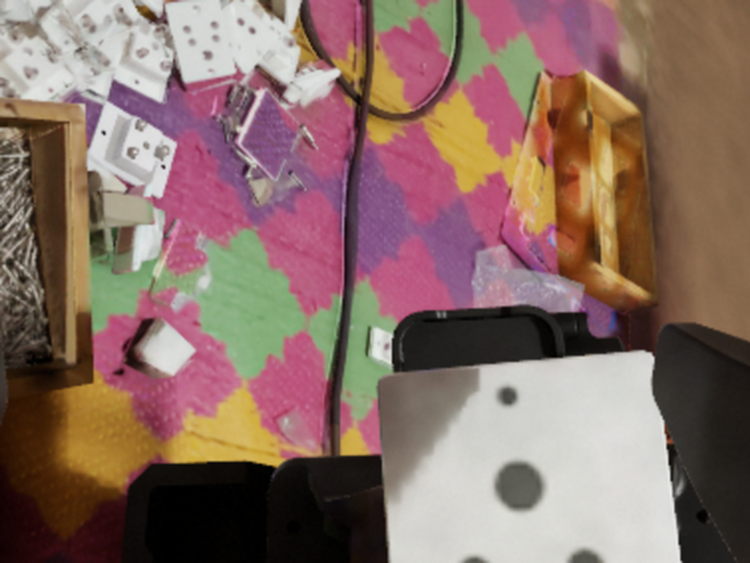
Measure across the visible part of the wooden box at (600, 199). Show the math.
Physical size ≈ 25.4 cm
Endpoints: (590, 74), (610, 305)
Apparent size = √((610 - 590)² + (305 - 74)²) = 232 px
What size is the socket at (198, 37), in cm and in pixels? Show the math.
Physical size ≈ 5.4 cm
Endpoints: (189, 0), (208, 79)
Apparent size = √((208 - 189)² + (79 - 0)²) = 81 px
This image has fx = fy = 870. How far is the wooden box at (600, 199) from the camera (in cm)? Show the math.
Distance = focal length · physical size / apparent size = 870 · 25.4 / 232 = 95.2 cm
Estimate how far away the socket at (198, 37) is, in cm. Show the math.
Distance = focal length · physical size / apparent size = 870 · 5.4 / 81 = 58.0 cm
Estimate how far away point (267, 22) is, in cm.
64.1
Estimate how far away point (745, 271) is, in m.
1.250
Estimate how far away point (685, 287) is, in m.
1.100
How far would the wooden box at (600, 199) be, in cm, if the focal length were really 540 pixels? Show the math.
Distance = focal length · physical size / apparent size = 540 · 25.4 / 232 = 59.1 cm
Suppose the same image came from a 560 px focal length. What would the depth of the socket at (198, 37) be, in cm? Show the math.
Distance = focal length · physical size / apparent size = 560 · 5.4 / 81 = 37.3 cm
